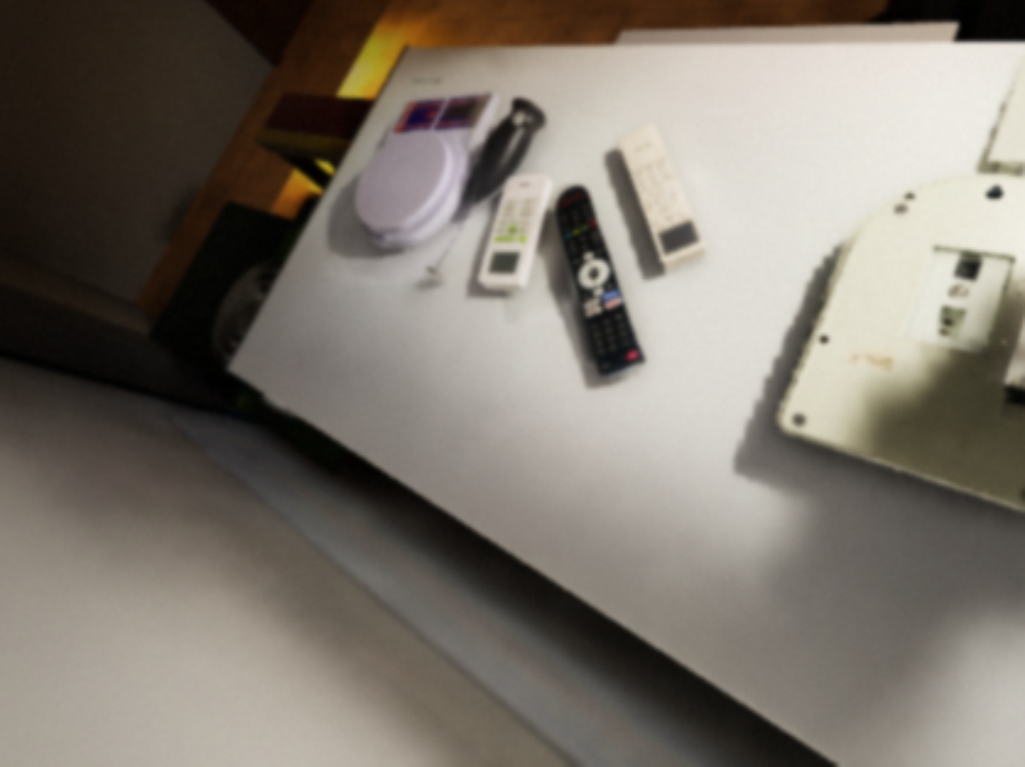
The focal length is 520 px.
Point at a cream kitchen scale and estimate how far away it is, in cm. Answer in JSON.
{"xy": [901, 309], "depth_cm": 36.6}
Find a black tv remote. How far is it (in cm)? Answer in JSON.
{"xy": [606, 322], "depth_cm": 48.5}
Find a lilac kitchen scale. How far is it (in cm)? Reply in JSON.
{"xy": [391, 209], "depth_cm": 63.7}
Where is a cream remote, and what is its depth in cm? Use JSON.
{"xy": [680, 246], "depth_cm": 47.5}
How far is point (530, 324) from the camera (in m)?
0.54
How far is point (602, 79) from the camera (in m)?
0.61
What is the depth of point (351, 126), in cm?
101.2
